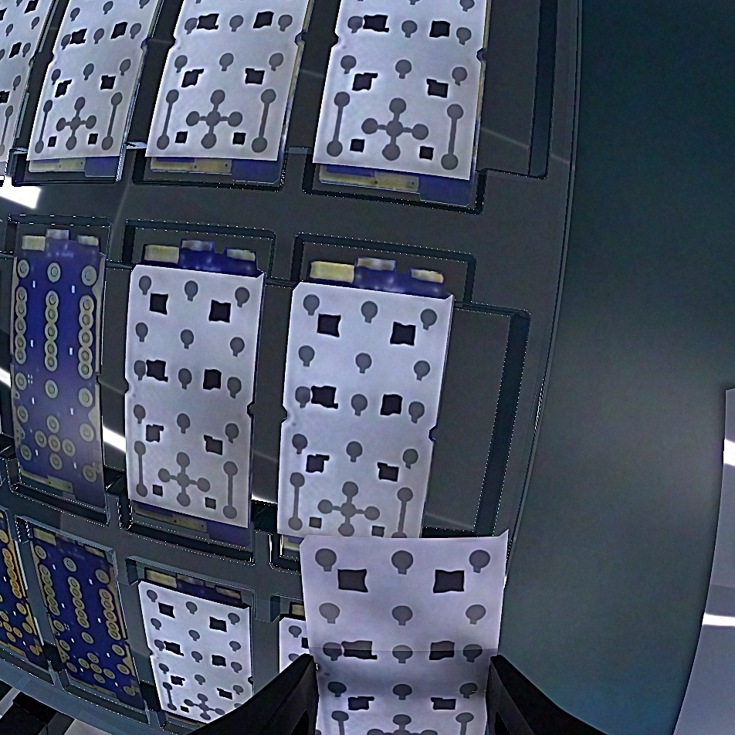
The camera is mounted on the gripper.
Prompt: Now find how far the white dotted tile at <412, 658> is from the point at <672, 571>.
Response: roughly 0.121 metres

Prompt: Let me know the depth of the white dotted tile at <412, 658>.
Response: roughly 0.100 metres

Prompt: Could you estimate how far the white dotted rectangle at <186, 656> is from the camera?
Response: roughly 0.160 metres

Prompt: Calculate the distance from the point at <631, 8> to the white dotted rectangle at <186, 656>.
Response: roughly 0.295 metres

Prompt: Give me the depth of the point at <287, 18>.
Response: roughly 0.119 metres

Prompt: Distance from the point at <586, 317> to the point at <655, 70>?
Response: roughly 0.093 metres

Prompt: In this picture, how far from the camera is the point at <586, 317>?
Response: roughly 0.140 metres

